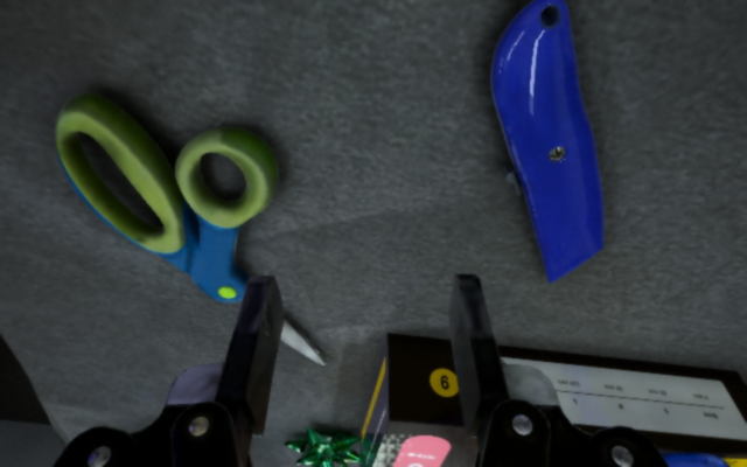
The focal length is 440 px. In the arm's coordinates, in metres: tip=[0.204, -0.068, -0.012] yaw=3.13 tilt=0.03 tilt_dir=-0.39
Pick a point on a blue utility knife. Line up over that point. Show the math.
Blue utility knife: at (524, 112)
Where the gripper would land: (372, 153)
Error right in the picture ≈ 0.057 m
Error up in the picture ≈ 0.028 m
Picture right, in the arm's axes = (cos(yaw), sin(yaw)) = (cos(3.13), sin(3.13)) = (-1.000, 0.012)
Picture up, in the arm's axes = (-sin(yaw), cos(yaw)) = (-0.012, -1.000)
Move = error right × picture right + error up × picture up = 0.057 × (-1.000, 0.012) + 0.028 × (-0.012, -1.000) = (-0.057, -0.027) m
Goal = tip + move = (0.204, -0.068) + (-0.057, -0.027) = (0.147, -0.095) m
Distance to move = √((-0.057)² + (-0.027)²) = 0.063 m
Lined up before the move (within 0.02 m)? 0.063 ≥ 0.02, so no
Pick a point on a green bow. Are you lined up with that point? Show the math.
Green bow: at (329, 445)
Where the gripper would land: (372, 153)
Error right in the picture ≈ -0.034 m
Error up in the picture ≈ -0.256 m
Picture right, in the arm's axes = (cos(yaw), sin(yaw)) = (cos(3.13), sin(3.13)) = (-1.000, 0.012)
Picture up, in the arm's axes = (-sin(yaw), cos(yaw)) = (-0.012, -1.000)
Move = error right × picture right + error up × picture up = -0.034 × (-1.000, 0.012) + (-0.256) × (-0.012, -1.000) = (0.037, 0.256) m
Goal = tip + move = (0.204, -0.068) + (0.037, 0.256) = (0.241, 0.188) m
Distance to move = √(0.037² + 0.256²) = 0.259 m
Lined up (within 0.02 m)? 0.259 ≥ 0.02, so no
